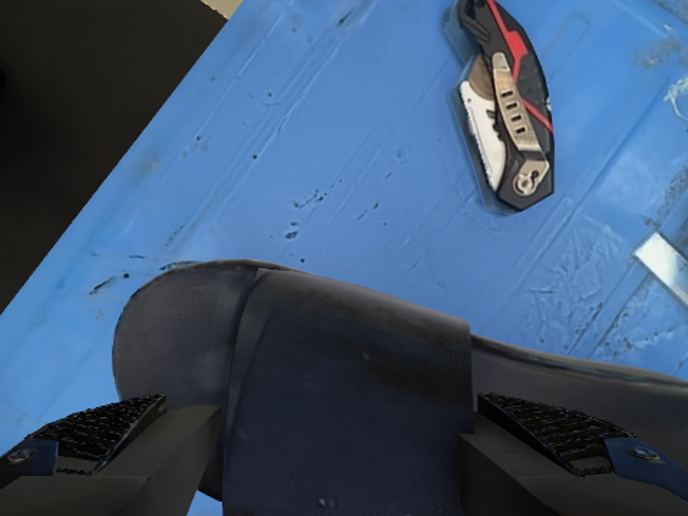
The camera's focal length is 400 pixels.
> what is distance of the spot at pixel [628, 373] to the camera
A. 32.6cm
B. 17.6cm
B
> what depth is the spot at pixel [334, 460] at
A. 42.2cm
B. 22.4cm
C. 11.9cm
C
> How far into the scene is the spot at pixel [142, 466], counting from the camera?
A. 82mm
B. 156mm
A
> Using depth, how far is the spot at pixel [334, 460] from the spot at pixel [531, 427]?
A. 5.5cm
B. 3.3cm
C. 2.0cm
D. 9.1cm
A
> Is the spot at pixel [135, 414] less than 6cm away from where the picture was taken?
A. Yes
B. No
B
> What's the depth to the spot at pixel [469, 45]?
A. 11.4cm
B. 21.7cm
B
